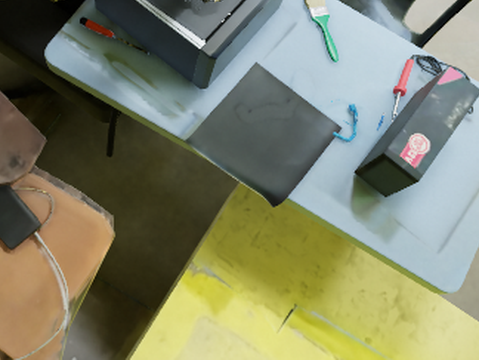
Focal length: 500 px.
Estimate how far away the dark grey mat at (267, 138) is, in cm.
120.8
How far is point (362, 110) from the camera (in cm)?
128.6
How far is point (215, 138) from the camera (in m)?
1.204
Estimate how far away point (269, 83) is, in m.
1.272
